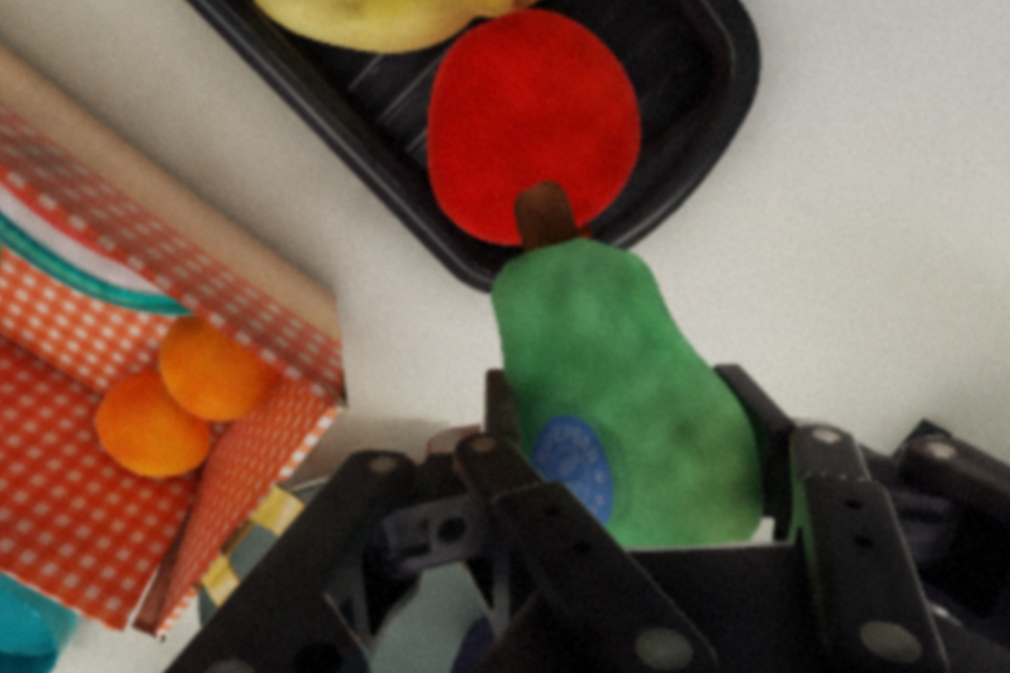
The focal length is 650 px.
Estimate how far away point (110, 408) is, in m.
0.321
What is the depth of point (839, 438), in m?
0.122
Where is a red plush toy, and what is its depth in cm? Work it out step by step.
Location: (487, 132)
Edge pixels: (428, 127), (640, 127)
Size in pixels = 640 - 428 = 212 px
Real size ≈ 7.4 cm
Distance = focal length * real size / size in pixels = 650 * 7.4 / 212 = 22.7 cm
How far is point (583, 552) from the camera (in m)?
0.087
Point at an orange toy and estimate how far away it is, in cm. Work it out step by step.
Location: (135, 418)
Edge pixels: (111, 388), (189, 470)
Size in pixels = sqrt((189 - 111)^2 + (470 - 388)^2) = 113 px
Real size ≈ 5.6 cm
Distance = focal length * real size / size in pixels = 650 * 5.6 / 113 = 32.2 cm
